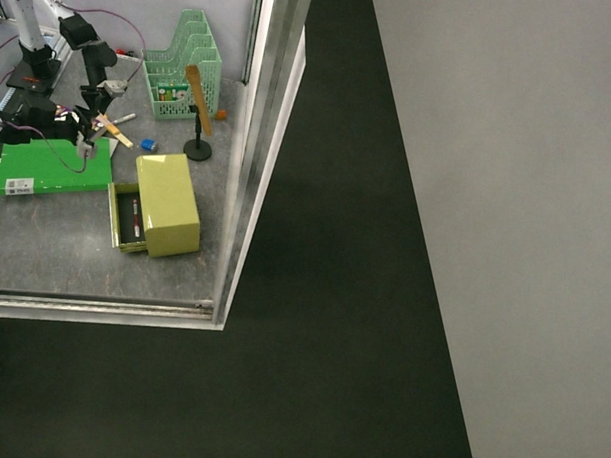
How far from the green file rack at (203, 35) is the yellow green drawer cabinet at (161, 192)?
72 centimeters
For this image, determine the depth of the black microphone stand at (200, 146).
141 centimeters
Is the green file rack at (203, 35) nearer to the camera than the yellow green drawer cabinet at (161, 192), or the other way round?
the yellow green drawer cabinet
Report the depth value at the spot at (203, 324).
115 centimeters
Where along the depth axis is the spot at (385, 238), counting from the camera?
245 centimeters
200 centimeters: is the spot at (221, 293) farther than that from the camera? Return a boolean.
false
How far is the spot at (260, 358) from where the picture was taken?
182 centimeters
